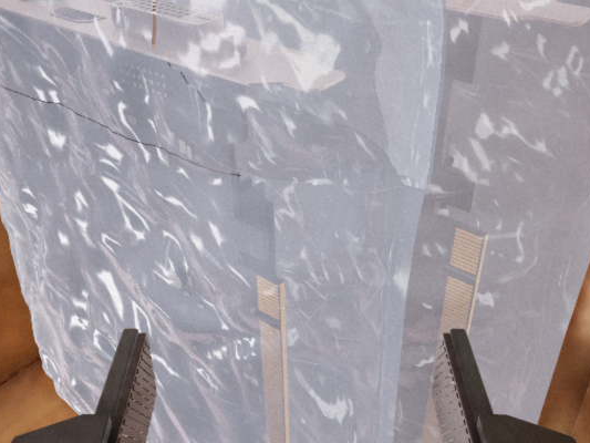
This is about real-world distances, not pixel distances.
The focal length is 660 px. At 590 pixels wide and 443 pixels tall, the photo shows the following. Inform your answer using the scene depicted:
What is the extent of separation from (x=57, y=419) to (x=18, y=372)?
0.031 meters

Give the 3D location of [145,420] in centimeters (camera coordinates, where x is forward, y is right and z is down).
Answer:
(13.8, -3.1, 4.2)

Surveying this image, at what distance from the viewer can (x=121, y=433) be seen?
0.119m

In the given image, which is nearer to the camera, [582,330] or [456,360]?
[456,360]

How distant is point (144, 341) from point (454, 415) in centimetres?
6.5

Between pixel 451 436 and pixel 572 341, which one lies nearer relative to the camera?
pixel 451 436

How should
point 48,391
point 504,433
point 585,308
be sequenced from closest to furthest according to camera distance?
point 504,433 < point 585,308 < point 48,391

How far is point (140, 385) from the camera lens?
13.5cm

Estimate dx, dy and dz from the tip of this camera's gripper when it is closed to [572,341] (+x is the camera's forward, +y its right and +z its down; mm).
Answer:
(9, 67, 1)

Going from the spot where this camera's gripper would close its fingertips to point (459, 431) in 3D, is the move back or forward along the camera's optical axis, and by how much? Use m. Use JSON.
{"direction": "back", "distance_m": 0.026}

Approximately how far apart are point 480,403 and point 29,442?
0.267 ft

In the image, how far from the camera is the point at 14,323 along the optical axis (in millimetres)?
251

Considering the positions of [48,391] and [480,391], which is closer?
[480,391]

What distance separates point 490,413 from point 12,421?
0.616ft

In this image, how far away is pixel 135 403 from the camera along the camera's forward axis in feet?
0.430

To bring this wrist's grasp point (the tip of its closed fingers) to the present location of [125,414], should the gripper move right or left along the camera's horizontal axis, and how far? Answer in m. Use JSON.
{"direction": "left", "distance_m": 0.031}

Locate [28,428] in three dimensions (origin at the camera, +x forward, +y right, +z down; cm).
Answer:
(23.9, -9.7, 7.5)

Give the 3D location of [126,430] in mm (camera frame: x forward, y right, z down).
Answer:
(123, -31, 39)

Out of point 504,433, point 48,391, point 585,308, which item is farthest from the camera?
point 48,391

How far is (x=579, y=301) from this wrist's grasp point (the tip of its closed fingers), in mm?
67

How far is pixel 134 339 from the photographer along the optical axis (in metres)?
0.138

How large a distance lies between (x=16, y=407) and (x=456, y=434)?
0.601 feet

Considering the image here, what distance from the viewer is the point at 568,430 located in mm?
172

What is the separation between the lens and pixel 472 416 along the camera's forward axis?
0.399 ft

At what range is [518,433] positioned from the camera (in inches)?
4.53

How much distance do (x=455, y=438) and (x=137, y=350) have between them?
0.066 m

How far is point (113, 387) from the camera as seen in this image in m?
0.127
